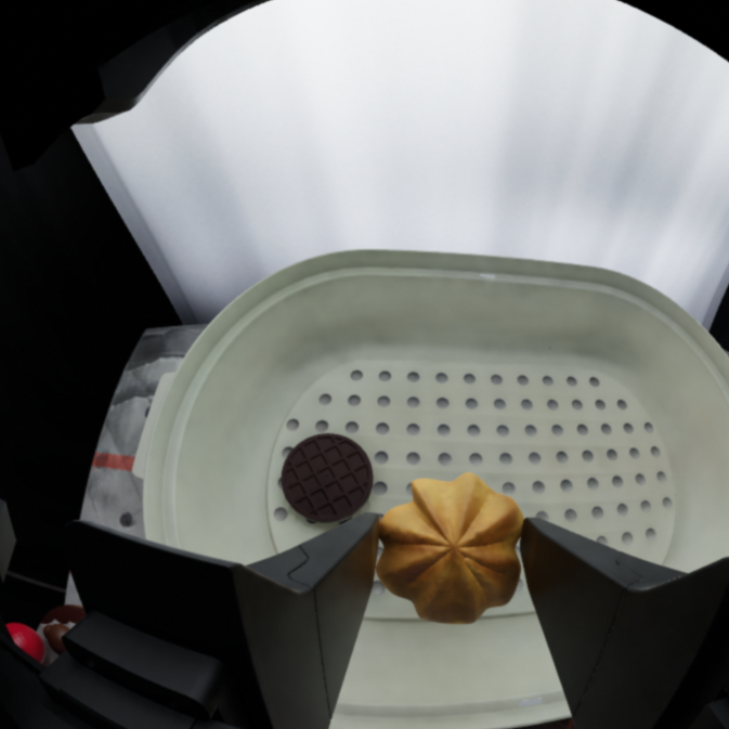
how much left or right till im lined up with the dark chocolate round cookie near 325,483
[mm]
53 millimetres to the left

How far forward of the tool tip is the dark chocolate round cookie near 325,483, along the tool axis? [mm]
70 millimetres

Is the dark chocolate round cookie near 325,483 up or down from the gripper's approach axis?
down

